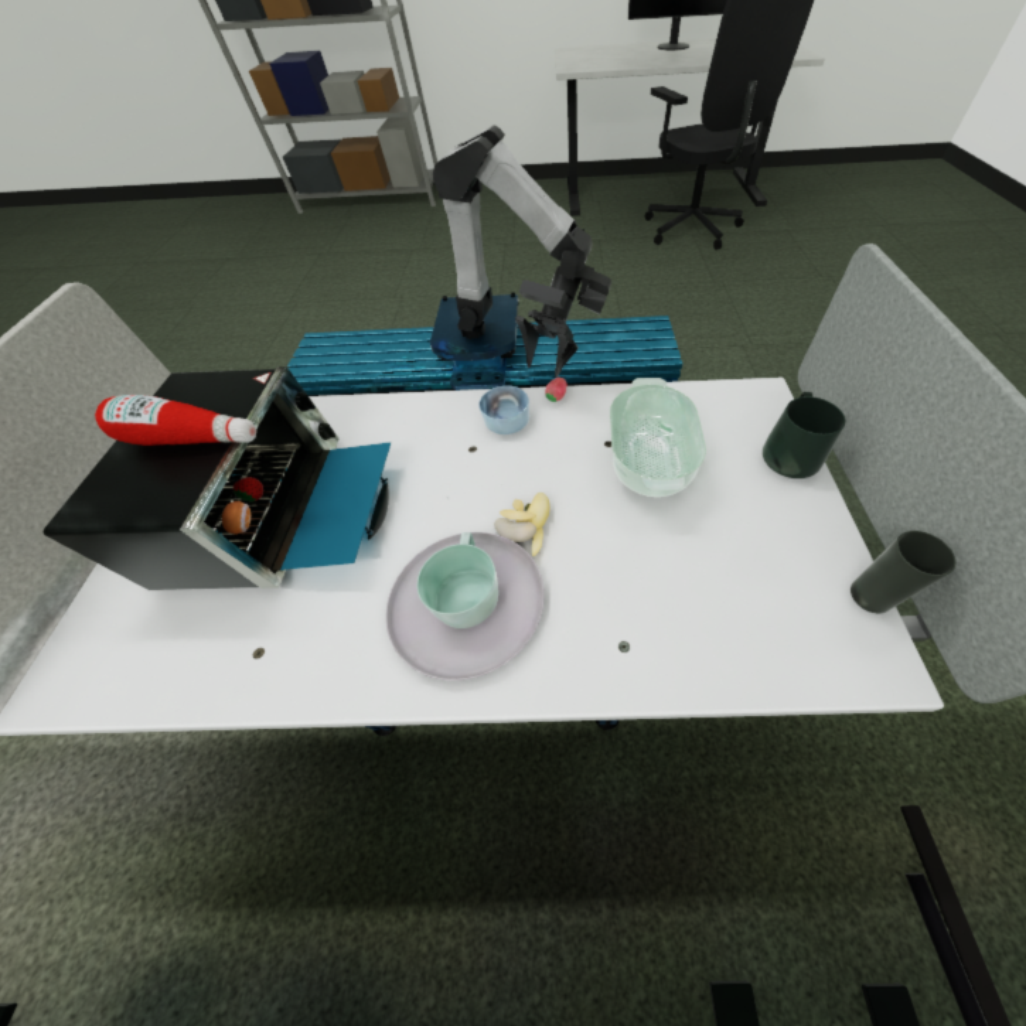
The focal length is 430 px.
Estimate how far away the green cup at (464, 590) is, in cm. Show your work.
Actual size ≈ 13.7 cm
Edge pixels: (435, 553), (486, 617)
Size in pixels = sqrt((486 - 435)^2 + (617 - 553)^2) = 82 px
Depth = focal length * actual size / size in pixels = 430 * 13.7 / 82 = 71.8 cm
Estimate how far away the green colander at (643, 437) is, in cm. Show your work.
Actual size ≈ 19.1 cm
Edge pixels: (611, 440), (703, 433)
Size in pixels = sqrt((703 - 611)^2 + (440 - 433)^2) = 92 px
Depth = focal length * actual size / size in pixels = 430 * 19.1 / 92 = 89.3 cm
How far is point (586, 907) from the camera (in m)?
0.955
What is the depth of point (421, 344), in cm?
121.8
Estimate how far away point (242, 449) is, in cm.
71.5
